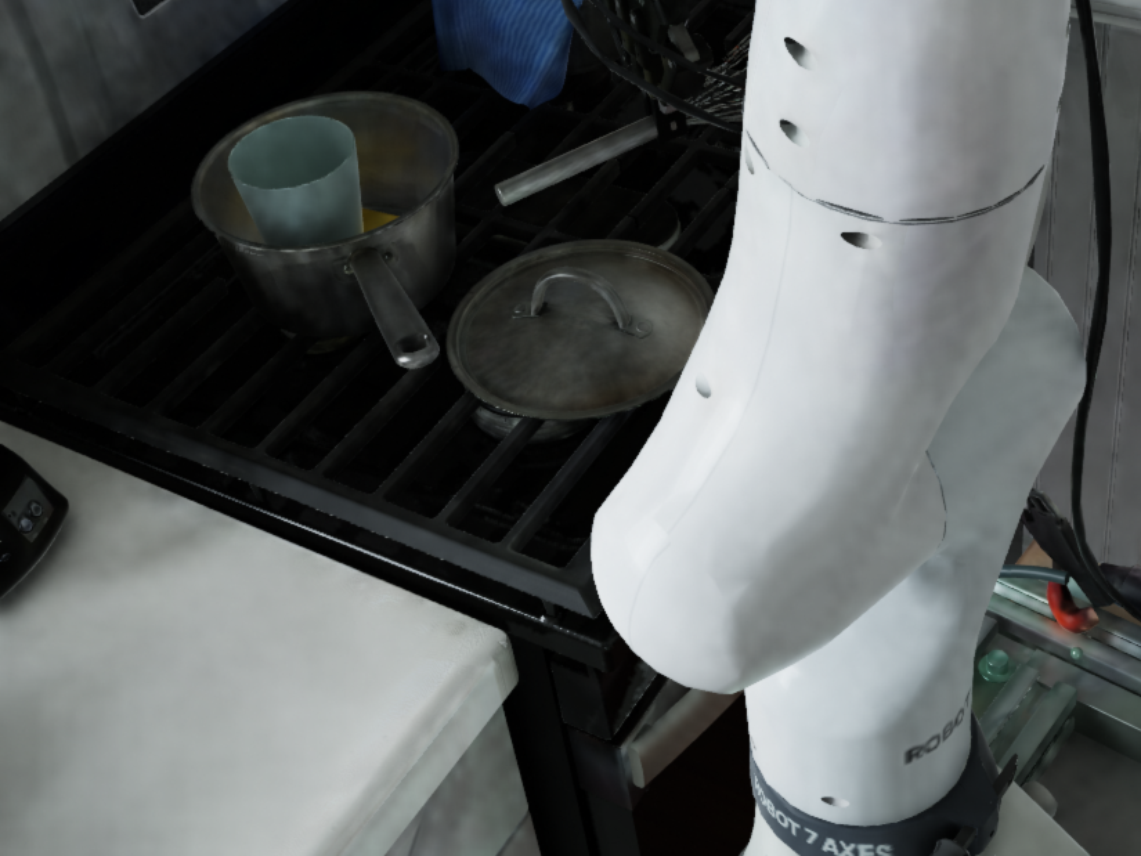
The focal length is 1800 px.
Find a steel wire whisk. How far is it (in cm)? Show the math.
Pixel: (544, 172)
Edges: (497, 196), (655, 125)
Size in pixels = √((655 - 497)² + (196 - 125)²) = 173 px
Real size ≈ 11.7 cm
Distance = focal length × real size / size in pixels = 1800 × 11.7 / 173 = 121.7 cm
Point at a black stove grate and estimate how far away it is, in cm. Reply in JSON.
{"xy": [428, 534], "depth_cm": 115.0}
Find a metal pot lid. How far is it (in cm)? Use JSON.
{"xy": [559, 321], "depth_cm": 127.1}
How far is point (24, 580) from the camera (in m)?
1.196
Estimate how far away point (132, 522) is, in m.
1.229
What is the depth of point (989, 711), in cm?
109.5
